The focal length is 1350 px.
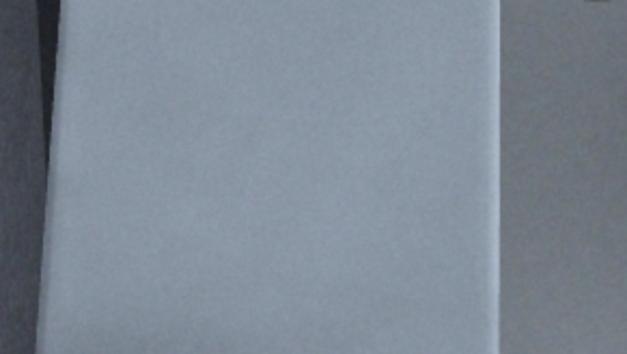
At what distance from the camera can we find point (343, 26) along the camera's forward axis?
0.158 meters

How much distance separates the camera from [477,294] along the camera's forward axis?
0.150 meters

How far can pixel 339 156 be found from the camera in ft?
0.504

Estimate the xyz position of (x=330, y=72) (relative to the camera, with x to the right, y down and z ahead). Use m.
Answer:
(0.002, -0.012, 0.156)

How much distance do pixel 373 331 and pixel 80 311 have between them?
0.033 metres

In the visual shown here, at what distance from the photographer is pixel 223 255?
0.151 m

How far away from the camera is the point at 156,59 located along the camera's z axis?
0.514ft

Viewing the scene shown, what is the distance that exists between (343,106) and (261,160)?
1.1 cm

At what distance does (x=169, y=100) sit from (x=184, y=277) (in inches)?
0.82

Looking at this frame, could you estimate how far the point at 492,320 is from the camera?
0.149m

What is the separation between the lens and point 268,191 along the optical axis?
0.501 feet

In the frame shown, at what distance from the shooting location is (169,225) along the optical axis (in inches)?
5.98

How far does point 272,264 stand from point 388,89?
0.96 inches

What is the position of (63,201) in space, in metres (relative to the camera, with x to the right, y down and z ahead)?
(-0.028, 0.003, 0.153)

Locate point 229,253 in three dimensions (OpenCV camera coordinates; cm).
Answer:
(-0.9, 0.9, 15.1)

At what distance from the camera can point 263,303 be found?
0.150 meters
